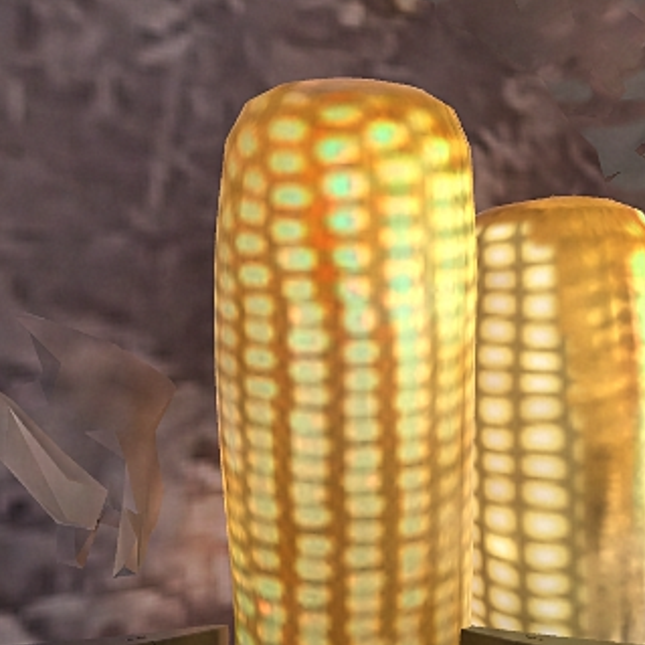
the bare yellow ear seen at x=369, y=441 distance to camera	149 mm
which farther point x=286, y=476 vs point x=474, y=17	point x=474, y=17
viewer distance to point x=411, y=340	146 mm
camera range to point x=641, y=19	178 mm
